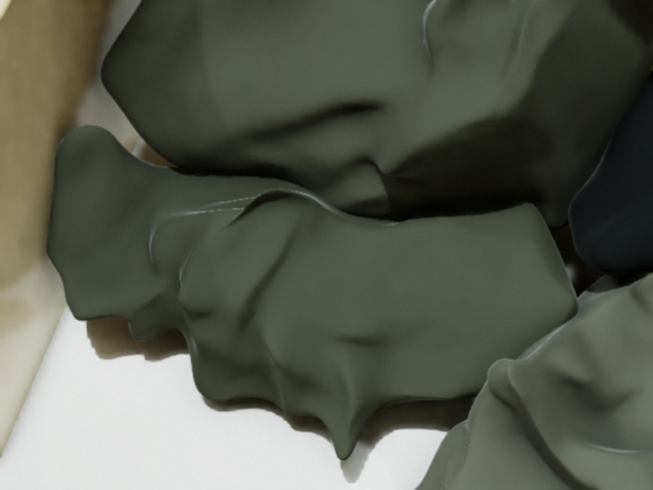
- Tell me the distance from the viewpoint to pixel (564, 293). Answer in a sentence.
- The estimated depth of pixel (564, 293) from the camera is 429 mm.
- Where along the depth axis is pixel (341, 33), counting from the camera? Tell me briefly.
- The depth of pixel (341, 33) is 442 mm.
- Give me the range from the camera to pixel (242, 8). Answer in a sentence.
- From the look of it, pixel (242, 8) is 459 mm from the camera.
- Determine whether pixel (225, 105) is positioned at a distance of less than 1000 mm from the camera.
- Yes.
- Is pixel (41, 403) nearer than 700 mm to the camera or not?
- Yes.
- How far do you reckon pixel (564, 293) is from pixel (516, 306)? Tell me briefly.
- Pixel (564, 293) and pixel (516, 306) sit about 17 mm from each other.
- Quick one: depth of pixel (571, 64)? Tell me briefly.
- Pixel (571, 64) is at a depth of 418 mm.
